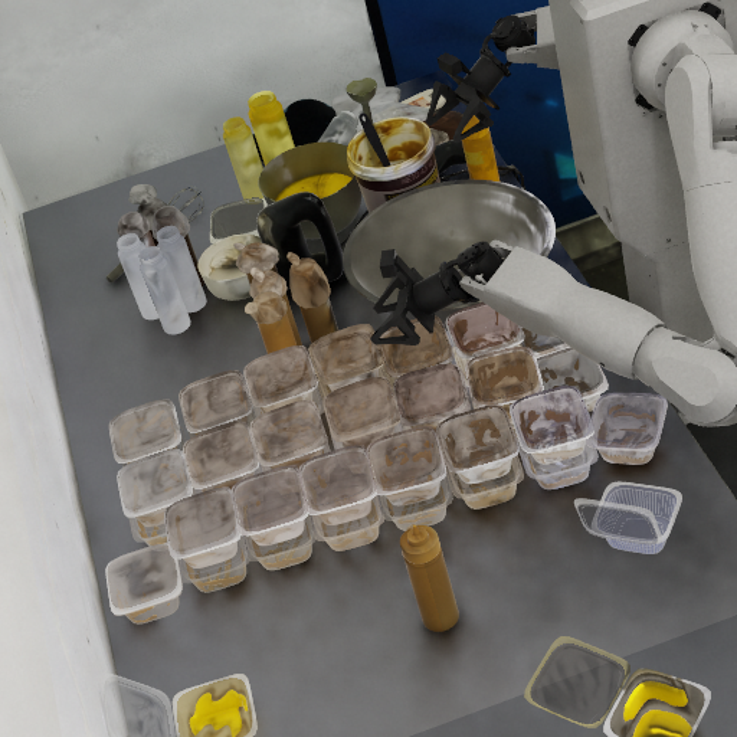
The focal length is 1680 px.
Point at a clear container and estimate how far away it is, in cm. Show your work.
Position in the image: (562, 687)
Edges: (538, 668), (698, 726)
Apparent span = √((698 − 538)² + (726 − 668)²) = 170 px
Real span ≈ 23.3 cm
Depth = focal length × real span / apparent span = 1680 × 23.3 / 170 = 230.3 cm
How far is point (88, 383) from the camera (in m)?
3.19
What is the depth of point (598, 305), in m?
2.52
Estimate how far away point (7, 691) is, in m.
1.79
